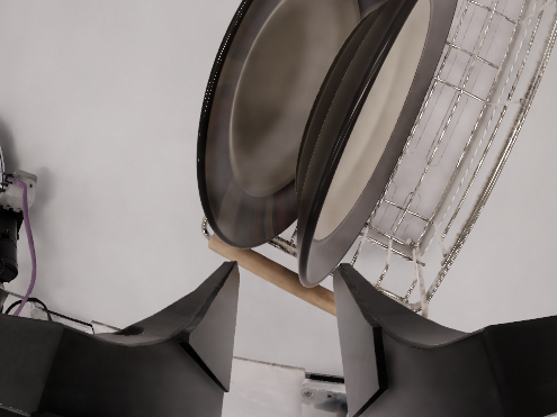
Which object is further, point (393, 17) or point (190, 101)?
point (190, 101)

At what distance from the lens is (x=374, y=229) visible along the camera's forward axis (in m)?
0.357

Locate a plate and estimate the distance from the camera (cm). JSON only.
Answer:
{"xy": [382, 92], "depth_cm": 25.5}

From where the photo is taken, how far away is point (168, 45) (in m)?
0.445

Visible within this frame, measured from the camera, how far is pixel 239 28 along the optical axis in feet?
0.434

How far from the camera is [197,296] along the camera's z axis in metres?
0.108

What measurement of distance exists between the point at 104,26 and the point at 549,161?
63.3 cm

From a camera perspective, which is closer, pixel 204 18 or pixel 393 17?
pixel 393 17

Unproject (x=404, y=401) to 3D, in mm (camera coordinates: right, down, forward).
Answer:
(24, 38, 62)

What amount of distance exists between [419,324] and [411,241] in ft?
1.009

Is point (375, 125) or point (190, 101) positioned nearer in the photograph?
point (375, 125)

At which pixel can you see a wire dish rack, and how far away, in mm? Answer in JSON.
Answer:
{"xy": [496, 169], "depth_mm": 213}

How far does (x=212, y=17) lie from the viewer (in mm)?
418

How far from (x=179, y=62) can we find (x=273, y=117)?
278 millimetres

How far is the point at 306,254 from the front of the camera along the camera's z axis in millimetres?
158

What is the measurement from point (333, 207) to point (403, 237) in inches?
5.70

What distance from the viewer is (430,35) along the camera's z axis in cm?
24.1

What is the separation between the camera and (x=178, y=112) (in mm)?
460

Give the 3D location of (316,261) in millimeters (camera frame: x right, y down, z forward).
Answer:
(24, 34, 231)
